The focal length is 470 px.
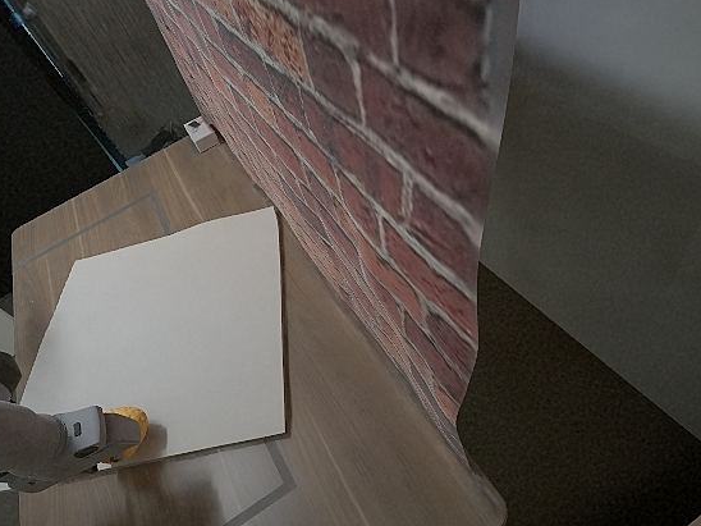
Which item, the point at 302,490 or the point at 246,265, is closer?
the point at 302,490

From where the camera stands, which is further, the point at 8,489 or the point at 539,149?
the point at 539,149

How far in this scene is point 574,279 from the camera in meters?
1.550

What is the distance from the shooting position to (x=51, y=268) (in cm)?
132.6

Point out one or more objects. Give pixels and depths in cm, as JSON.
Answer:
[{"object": "small white box", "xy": [201, 135], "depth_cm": 150.2}]

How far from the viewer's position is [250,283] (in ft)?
3.525

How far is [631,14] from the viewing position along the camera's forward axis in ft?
3.149

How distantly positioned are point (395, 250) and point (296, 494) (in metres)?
0.517

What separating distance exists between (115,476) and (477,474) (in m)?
0.656

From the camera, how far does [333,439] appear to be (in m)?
0.802

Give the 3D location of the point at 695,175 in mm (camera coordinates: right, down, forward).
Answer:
(719, -180, 1017)

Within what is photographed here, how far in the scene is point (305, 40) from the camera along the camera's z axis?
0.402 metres

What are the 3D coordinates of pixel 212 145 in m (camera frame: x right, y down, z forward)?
(-0.448, -0.380, 1.522)

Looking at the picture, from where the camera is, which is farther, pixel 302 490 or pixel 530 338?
pixel 530 338

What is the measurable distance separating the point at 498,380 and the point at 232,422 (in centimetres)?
113.6

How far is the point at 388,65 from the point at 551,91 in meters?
1.089

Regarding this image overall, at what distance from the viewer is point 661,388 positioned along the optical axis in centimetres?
145.9

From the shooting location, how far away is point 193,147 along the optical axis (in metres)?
1.557
